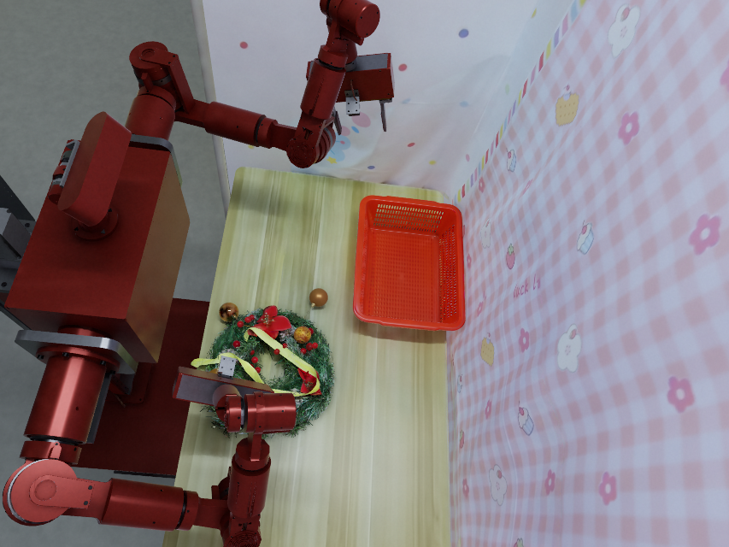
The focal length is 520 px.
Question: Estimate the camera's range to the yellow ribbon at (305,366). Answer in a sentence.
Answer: From the lens, the yellow ribbon at (305,366) is about 118.3 centimeters away.

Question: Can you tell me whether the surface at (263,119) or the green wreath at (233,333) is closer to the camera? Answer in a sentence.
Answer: Between the surface at (263,119) and the green wreath at (233,333), the lens is nearest to the surface at (263,119).

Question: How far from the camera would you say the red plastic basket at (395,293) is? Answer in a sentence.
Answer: The range from the camera to the red plastic basket at (395,293) is 137.2 centimeters.

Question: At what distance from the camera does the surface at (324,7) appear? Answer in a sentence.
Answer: The surface at (324,7) has a depth from the camera of 87.3 centimeters.

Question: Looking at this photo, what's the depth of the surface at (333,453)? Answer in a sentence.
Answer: The estimated depth of the surface at (333,453) from the camera is 117.8 centimeters.

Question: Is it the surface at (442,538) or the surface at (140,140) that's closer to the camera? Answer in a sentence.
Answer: Of the surface at (442,538) and the surface at (140,140), the lower depth value goes to the surface at (140,140).

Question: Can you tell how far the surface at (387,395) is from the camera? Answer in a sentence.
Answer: From where the picture was taken, the surface at (387,395) is about 125.5 centimeters away.

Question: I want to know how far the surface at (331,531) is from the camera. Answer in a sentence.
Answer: The surface at (331,531) has a depth from the camera of 110.9 centimeters.

